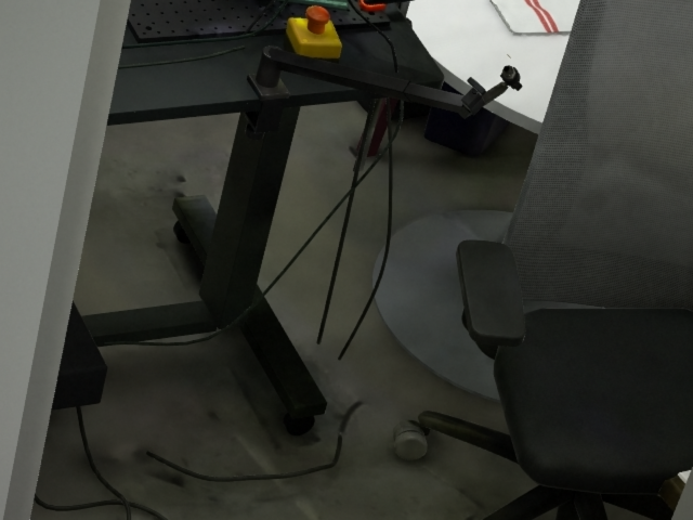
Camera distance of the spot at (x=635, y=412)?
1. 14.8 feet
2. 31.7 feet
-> 1
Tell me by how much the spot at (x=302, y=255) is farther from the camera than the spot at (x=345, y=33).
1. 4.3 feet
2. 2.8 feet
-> 2
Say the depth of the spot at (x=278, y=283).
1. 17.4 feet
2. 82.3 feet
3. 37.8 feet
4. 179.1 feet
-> 1
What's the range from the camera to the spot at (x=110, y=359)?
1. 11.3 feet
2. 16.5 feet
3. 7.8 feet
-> 2
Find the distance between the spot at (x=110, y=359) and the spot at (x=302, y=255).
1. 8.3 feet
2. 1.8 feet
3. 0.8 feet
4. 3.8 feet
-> 2
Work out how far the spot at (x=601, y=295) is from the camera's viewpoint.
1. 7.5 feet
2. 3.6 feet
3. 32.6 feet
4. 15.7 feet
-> 4
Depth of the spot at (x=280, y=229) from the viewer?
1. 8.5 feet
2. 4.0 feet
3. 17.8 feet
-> 3
